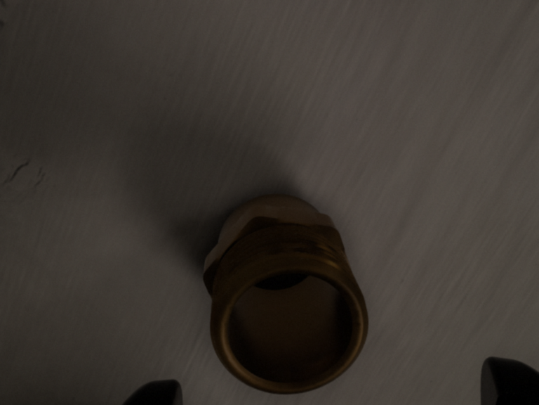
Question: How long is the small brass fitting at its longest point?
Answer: approximately 3.7 cm

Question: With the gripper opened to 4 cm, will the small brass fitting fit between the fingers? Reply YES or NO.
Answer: YES

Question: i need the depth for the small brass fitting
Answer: approximately 9.7 cm

